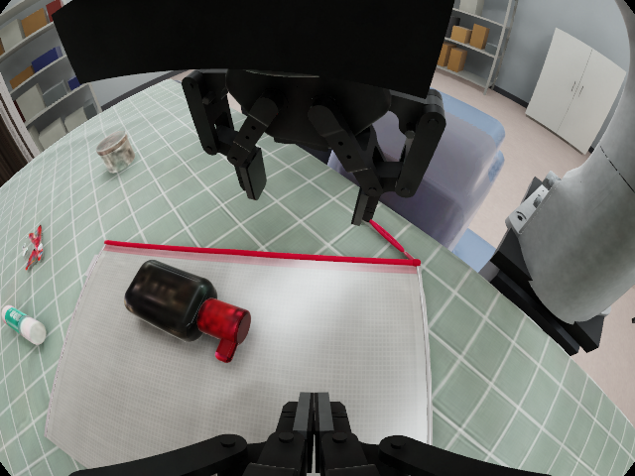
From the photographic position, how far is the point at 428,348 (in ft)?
0.611

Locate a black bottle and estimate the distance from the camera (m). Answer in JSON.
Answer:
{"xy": [166, 295], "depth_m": 0.181}

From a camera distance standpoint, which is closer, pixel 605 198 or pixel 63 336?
pixel 605 198

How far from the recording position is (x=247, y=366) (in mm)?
179

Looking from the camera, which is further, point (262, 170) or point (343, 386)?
point (262, 170)

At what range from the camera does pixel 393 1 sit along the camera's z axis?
0.081 feet

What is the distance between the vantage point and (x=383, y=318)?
0.666 ft

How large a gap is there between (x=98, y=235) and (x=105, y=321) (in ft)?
0.416

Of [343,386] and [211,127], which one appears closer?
[211,127]

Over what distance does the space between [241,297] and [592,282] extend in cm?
31.6

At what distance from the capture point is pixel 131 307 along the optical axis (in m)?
0.175

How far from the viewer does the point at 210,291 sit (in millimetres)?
191

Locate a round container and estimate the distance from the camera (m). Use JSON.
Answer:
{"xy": [113, 165], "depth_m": 0.317}

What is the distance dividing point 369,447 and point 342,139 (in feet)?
0.421

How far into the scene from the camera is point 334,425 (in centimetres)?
8.6

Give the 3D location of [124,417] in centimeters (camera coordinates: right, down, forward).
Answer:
(-15.5, 14.5, 14.1)

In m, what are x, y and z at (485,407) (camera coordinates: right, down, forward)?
(0.134, 0.135, 0.154)

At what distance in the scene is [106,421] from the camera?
135 mm

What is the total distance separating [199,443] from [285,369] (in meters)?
0.122
